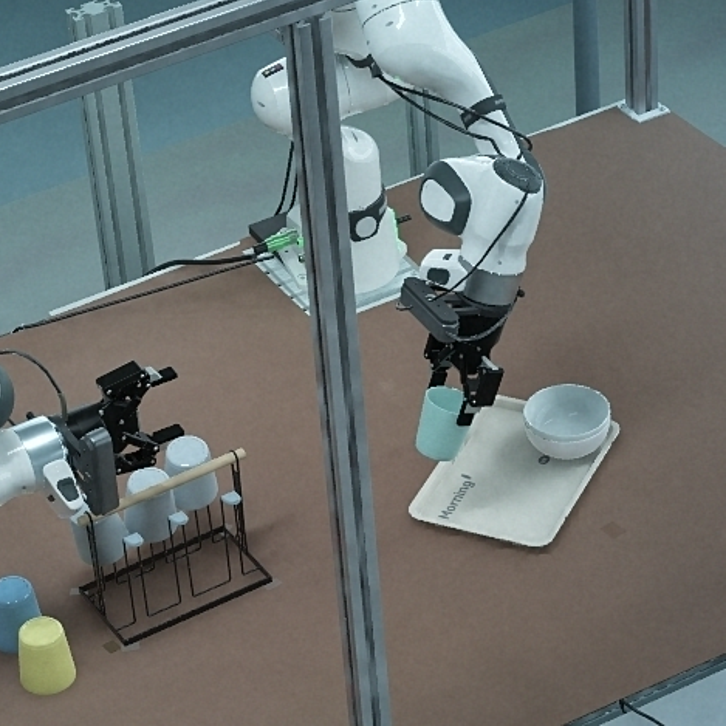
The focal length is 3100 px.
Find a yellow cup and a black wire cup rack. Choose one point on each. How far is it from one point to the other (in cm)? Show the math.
Yellow cup: pixel (34, 657), depth ≈ 402.9 cm
Black wire cup rack: pixel (237, 497), depth ≈ 409.6 cm
Gap across the image ≈ 33.3 cm
Depth gap = 409.6 - 402.9 = 6.7 cm
Distance = √(gap across the image² + depth gap²) = √(33.3² + 6.7²) = 34.0 cm
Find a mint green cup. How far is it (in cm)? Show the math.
Position in the image: (441, 437)
Edge pixels: (438, 461), (452, 388)
Size in the image = √((452 - 438)² + (461 - 388)²) = 74 px
Physical size ≈ 10.3 cm
Depth = focal length × physical size / size in the image = 3100 × 10.3 / 74 = 431.5 cm
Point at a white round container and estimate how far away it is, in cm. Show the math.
Position in the image: (573, 434)
Edge pixels: (523, 421), (609, 421)
Size in the image = 609 - 523 = 86 px
Physical size ≈ 12.0 cm
Depth = focal length × physical size / size in the image = 3100 × 12.0 / 86 = 432.6 cm
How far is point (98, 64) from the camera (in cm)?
309.7
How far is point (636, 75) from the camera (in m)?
5.01
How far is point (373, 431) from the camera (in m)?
4.45
